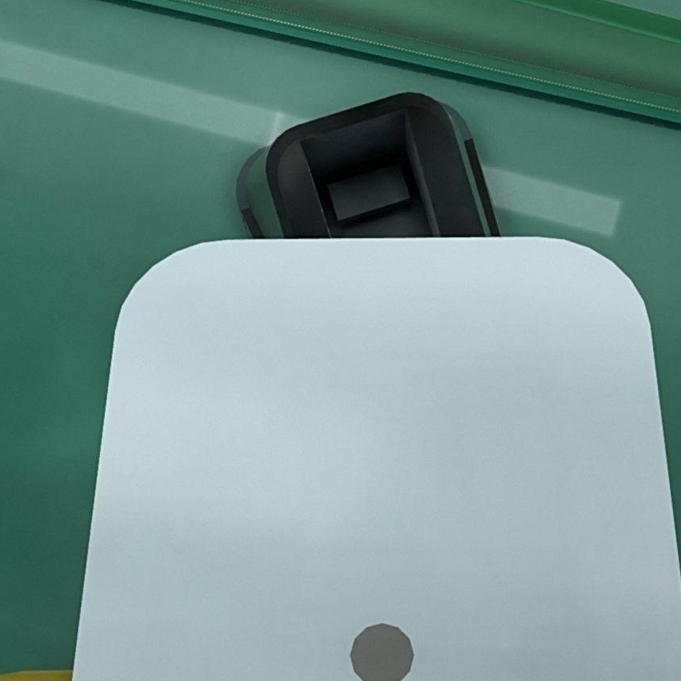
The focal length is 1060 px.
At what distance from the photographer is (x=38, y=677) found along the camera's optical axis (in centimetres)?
7.6

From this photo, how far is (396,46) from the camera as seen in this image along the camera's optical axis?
0.615 feet

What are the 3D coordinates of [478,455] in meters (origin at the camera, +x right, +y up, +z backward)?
(0.010, -0.009, -0.078)

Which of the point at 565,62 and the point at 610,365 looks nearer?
the point at 610,365

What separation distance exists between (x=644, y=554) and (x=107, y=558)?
0.126 feet

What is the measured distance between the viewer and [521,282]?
8.5cm

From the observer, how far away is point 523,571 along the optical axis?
74 millimetres

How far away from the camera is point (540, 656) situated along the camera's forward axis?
0.233 feet

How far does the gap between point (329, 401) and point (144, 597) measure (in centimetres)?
2.0

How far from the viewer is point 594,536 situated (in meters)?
0.075

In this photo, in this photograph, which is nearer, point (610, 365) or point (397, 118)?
point (610, 365)

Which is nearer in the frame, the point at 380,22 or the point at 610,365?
the point at 610,365

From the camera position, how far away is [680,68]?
0.189 metres

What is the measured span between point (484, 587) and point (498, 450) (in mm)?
10

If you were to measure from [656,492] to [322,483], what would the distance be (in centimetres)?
2.5

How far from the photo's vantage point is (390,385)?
3.21 inches

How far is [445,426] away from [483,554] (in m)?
0.010

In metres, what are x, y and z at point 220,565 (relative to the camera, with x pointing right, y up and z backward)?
(-0.009, -0.016, -0.076)

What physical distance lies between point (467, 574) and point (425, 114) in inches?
3.19

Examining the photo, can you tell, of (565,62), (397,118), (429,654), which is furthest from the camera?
(565,62)

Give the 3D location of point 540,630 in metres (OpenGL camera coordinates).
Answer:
(0.014, -0.020, -0.072)

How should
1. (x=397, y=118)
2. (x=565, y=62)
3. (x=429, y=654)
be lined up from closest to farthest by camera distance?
(x=429, y=654) → (x=397, y=118) → (x=565, y=62)

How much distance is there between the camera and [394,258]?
87mm
